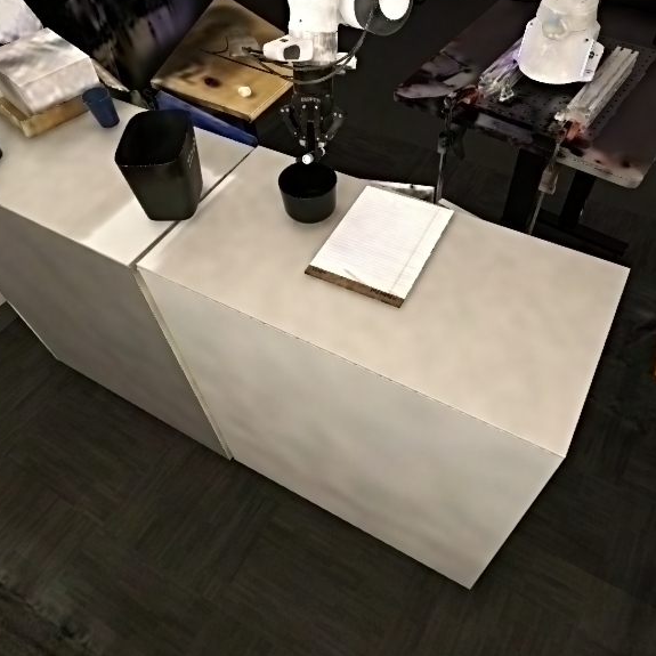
In this picture, how far from the camera is the white box at column 39, row 62? Round it. Say it as you would aloud. one hundred forty-seven centimetres
is the white notepad at column 379, row 241 nearer to camera compared to the cardboard packaging at column 24, row 124 yes
how far away is point column 558, row 343 from the camera in this shot
Round it. Say it as you would aloud. one hundred centimetres
Which has more distance from the camera: the black trash bin at column 152, row 136 or point column 398, row 176? point column 398, row 176
I need to know if the blue cup at column 102, row 98 is closer than 200 centimetres to the camera. yes
how far away is point column 618, row 626 from the camera in this shot
Round it. Say it as you would aloud. one hundred sixty-three centimetres
